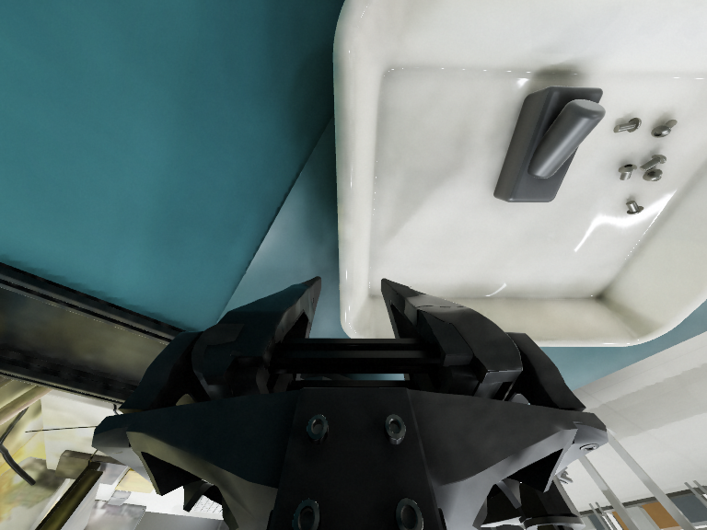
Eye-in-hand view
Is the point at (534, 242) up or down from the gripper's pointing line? up
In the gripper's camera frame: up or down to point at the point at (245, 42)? up
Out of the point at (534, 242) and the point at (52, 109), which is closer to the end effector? point at (534, 242)
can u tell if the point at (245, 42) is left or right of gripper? left
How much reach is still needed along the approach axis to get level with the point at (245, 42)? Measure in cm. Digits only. 3.6
